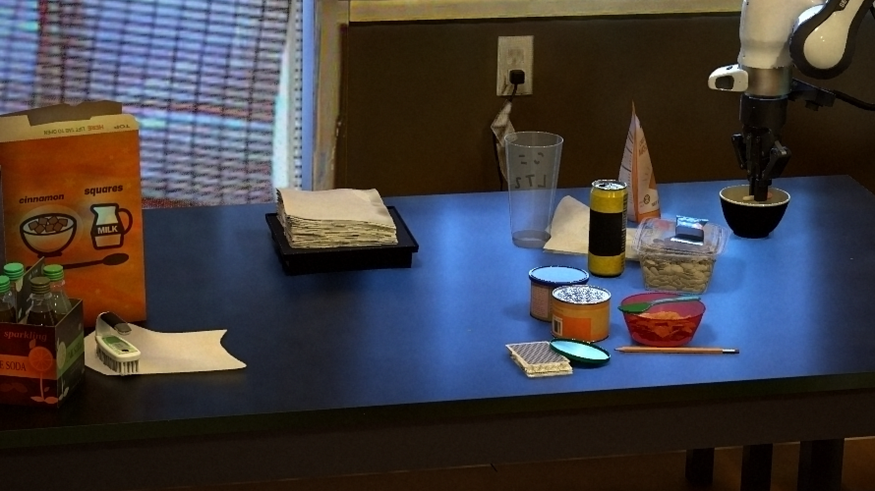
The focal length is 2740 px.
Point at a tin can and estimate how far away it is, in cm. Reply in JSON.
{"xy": [571, 319], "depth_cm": 391.3}
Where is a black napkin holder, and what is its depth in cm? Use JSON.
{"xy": [347, 257], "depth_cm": 420.2}
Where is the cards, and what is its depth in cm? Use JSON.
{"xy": [539, 349], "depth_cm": 385.2}
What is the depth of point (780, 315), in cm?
406.6
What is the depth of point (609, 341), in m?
3.937
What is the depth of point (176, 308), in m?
4.022
